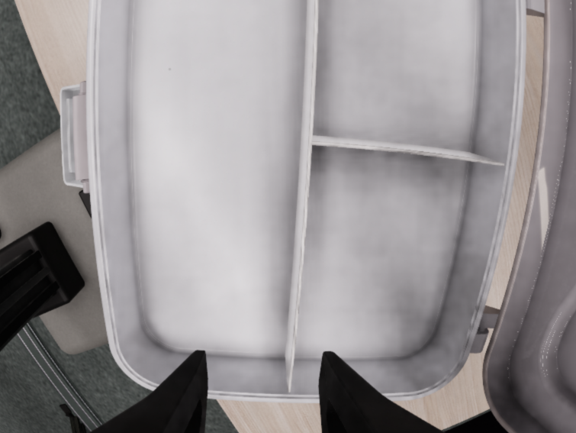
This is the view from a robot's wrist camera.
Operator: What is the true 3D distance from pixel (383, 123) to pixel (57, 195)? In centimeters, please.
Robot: 72.3 cm
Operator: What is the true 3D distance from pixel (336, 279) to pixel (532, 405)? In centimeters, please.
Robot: 11.2 cm
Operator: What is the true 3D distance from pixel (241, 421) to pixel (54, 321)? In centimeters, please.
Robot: 66.0 cm
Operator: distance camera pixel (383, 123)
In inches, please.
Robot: 5.9 in
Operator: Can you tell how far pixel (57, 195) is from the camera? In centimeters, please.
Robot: 67.9 cm
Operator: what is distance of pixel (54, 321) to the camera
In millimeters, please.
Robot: 755 mm
